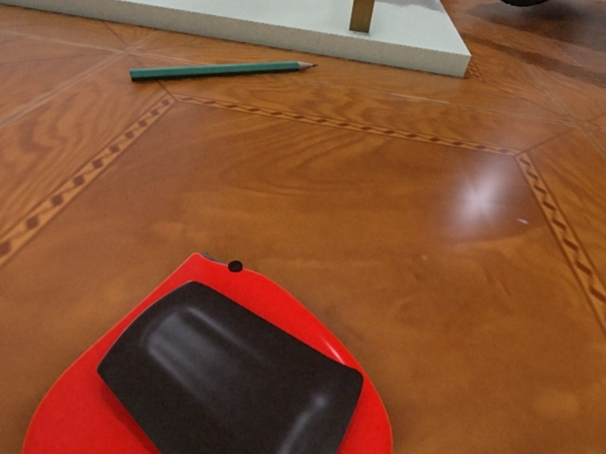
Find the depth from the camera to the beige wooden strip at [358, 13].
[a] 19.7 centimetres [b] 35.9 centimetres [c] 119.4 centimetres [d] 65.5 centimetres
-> b
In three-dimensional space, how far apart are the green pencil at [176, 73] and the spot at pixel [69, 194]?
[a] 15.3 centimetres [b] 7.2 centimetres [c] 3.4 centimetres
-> a
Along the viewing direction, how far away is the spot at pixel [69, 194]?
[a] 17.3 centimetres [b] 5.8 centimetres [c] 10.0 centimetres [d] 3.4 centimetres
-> a
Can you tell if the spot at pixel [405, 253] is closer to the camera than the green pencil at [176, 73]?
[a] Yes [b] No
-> a
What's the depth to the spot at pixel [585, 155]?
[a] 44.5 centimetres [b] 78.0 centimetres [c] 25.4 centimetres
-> c
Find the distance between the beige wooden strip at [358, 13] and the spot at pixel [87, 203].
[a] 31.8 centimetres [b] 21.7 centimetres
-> a
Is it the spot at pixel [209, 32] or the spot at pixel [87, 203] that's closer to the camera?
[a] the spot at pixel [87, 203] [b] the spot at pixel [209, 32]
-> a
